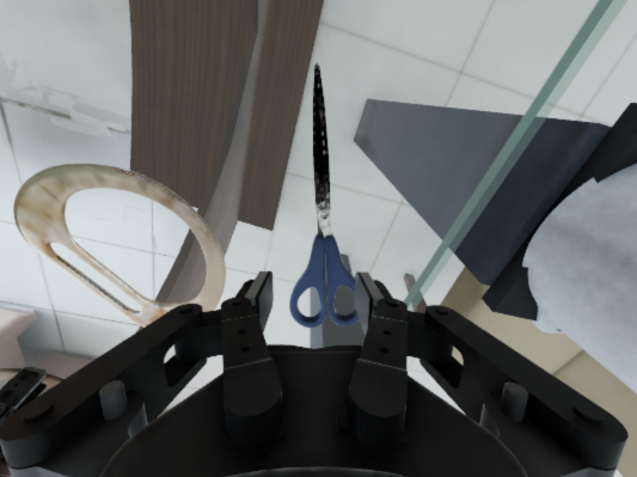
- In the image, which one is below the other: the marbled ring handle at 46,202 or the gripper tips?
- The gripper tips.
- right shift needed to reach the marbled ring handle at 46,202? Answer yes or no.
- No.
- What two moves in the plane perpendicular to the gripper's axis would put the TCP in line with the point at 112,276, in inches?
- 6.8in to the left, 0.8in down.
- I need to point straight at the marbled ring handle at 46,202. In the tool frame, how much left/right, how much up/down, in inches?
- 7.7in to the left, 1.8in up.
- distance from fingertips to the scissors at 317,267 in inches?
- 2.6in.
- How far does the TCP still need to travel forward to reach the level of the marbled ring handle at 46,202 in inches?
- 2.1in.
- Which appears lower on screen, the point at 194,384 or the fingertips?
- The point at 194,384.
